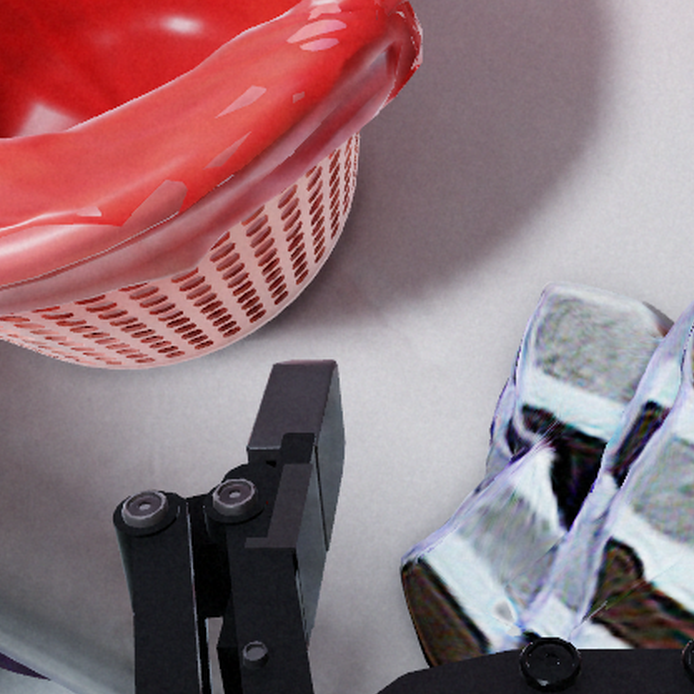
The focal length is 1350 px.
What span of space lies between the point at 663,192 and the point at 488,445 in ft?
0.476

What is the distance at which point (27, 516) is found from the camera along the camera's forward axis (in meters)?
0.617

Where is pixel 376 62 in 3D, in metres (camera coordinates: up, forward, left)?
(0.083, 0.393, -0.008)

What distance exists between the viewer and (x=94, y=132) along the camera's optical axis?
1.234 feet

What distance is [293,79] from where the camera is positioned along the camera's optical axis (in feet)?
1.198

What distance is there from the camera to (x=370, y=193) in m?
0.640

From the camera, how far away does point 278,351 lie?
623 millimetres

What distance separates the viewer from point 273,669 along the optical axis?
14.0 centimetres

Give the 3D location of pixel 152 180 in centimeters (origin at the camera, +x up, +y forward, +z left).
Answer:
(4.4, 36.0, 5.0)

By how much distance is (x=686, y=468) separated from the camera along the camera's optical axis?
0.536m

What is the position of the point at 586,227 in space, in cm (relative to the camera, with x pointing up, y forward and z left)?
(5.5, 62.1, -11.1)

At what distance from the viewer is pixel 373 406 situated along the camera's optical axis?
611 millimetres

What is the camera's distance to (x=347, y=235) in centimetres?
63.5
